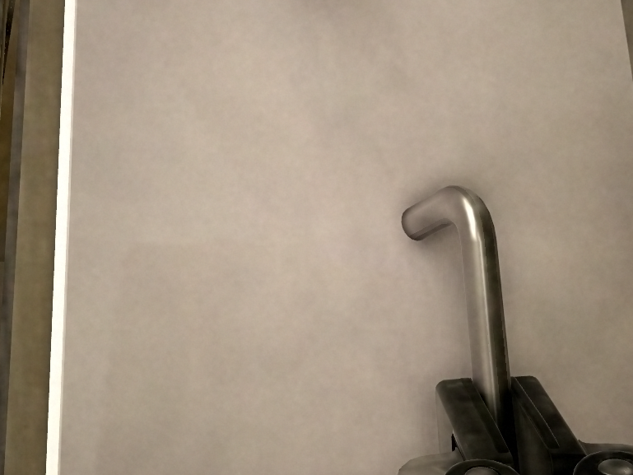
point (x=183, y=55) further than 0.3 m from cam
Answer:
no
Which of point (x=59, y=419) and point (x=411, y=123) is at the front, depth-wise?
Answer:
point (x=59, y=419)
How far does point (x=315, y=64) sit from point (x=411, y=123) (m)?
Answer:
0.027 m
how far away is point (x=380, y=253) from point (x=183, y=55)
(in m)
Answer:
0.061 m
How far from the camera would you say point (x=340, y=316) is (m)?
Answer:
0.180 m
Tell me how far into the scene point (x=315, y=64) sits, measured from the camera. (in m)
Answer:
0.194 m
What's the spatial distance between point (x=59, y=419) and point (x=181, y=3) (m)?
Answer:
0.091 m
